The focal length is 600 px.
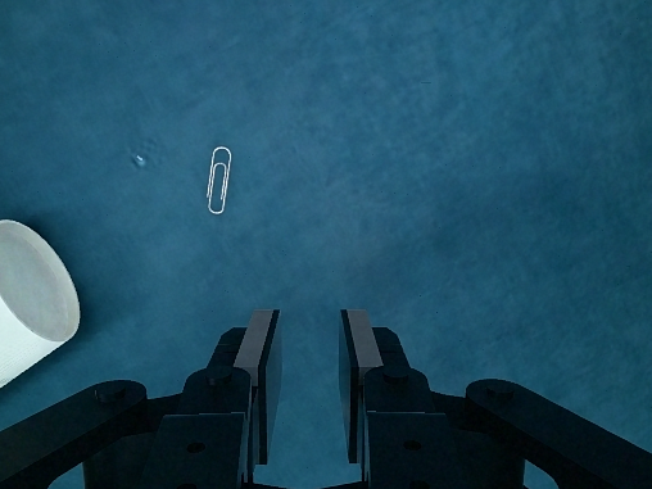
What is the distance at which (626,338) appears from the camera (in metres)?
0.272

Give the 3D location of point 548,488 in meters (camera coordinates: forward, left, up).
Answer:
(0.291, -0.110, -0.120)

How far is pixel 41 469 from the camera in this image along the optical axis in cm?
8.8

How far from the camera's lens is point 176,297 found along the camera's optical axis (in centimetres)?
26.3

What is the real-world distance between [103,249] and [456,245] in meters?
0.152

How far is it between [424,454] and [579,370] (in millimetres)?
224

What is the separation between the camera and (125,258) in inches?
10.15

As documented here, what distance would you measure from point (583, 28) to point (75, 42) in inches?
7.97

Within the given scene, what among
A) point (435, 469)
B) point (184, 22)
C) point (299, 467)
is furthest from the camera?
point (299, 467)

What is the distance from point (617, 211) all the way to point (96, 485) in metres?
0.233

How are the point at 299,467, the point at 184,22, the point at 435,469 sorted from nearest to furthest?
the point at 435,469 → the point at 184,22 → the point at 299,467

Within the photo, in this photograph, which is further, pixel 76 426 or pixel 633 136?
pixel 633 136

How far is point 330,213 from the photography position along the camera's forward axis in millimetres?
255

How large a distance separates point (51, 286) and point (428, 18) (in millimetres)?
189

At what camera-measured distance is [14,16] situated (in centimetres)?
23.3

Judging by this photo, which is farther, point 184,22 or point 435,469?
point 184,22

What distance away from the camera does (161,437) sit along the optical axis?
84mm

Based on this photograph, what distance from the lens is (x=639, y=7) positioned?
23.6 cm

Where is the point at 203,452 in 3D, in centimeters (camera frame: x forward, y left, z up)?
(8.1, 1.6, -2.8)

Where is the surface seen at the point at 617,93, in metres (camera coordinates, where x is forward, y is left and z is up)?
(0.245, -0.121, 0.063)

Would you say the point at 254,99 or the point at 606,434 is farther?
the point at 254,99

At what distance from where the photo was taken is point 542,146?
0.818ft

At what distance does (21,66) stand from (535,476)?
0.293 metres
